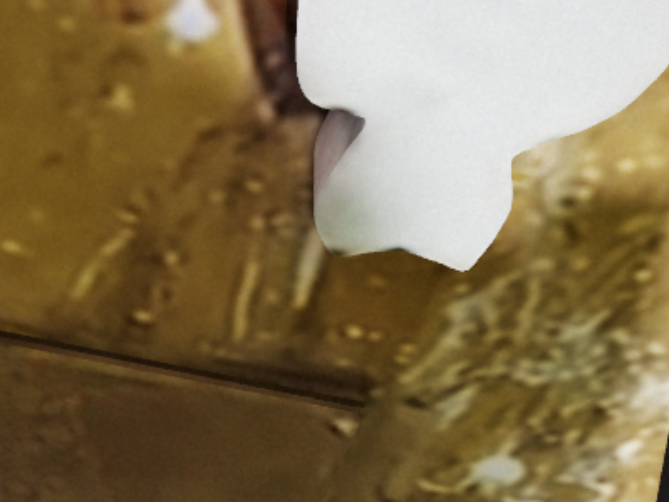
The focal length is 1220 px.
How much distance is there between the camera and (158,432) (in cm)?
22.3

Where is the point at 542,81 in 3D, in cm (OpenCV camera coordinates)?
(2.5, -2.1, 15.0)

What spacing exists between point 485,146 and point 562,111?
11 mm

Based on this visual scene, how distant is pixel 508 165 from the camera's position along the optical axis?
160 mm

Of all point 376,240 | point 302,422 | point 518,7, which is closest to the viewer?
point 518,7

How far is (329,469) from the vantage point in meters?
0.23

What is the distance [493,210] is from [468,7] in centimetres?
3.2

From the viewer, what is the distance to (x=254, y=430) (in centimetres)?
22.3

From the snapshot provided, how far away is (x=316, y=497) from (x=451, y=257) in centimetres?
8.4

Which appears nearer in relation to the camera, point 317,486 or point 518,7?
point 518,7

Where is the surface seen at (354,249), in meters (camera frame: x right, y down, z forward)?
(0.003, 0.000, 0.168)

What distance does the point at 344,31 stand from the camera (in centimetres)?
14.4

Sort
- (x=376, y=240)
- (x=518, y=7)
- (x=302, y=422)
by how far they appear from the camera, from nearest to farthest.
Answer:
(x=518, y=7)
(x=376, y=240)
(x=302, y=422)

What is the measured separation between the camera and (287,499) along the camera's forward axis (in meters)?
0.24

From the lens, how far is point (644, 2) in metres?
0.14

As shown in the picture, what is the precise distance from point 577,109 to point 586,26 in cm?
1.2

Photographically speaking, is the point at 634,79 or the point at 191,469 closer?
the point at 634,79

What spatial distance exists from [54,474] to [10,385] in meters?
0.03

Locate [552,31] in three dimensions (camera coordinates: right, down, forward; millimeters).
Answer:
(26, -26, 145)

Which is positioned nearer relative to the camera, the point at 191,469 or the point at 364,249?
the point at 364,249

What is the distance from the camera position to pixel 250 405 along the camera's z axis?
218 millimetres

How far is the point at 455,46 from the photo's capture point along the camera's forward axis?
14.6 centimetres
